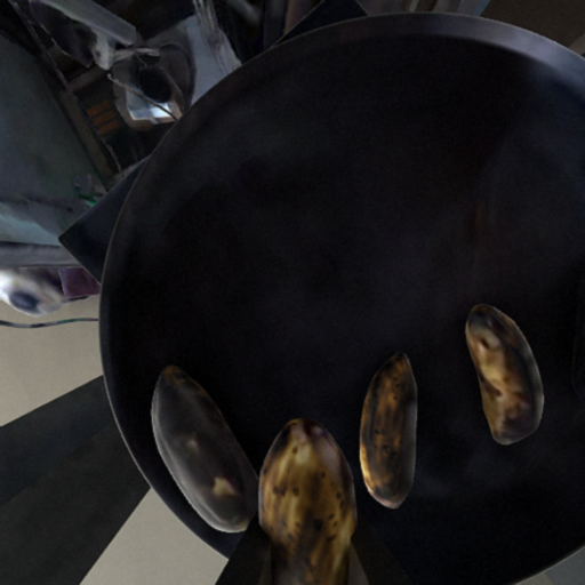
Q: How far is it from the elongated brown food at pixel (393, 417) over to the curved elongated food at pixel (486, 329)?
A: The 3D distance between the elongated brown food at pixel (393, 417) and the curved elongated food at pixel (486, 329) comes to 61 millimetres.
Q: Check which of the curved elongated food at pixel (486, 329) and the speckled elongated food at pixel (313, 551) is farther from the camera.
A: Given the curved elongated food at pixel (486, 329) and the speckled elongated food at pixel (313, 551), the farther one from the lens is the curved elongated food.
Q: Please determine how far apart pixel (498, 341) and the speckled elongated food at pixel (313, 551) are.
A: Between pixel (498, 341) and the speckled elongated food at pixel (313, 551), the distance is 116 millimetres.
Q: depth from camera for the elongated brown food at pixel (393, 417)
A: The distance between the lens and the elongated brown food at pixel (393, 417) is 127 millimetres.
